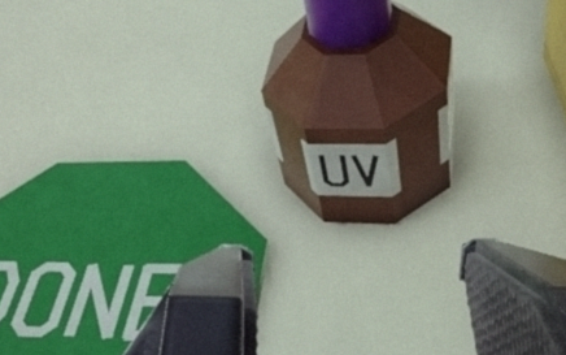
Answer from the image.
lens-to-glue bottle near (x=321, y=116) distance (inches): 8
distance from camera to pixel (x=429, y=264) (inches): 8
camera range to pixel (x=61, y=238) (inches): 9
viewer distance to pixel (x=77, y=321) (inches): 8
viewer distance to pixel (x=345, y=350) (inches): 8
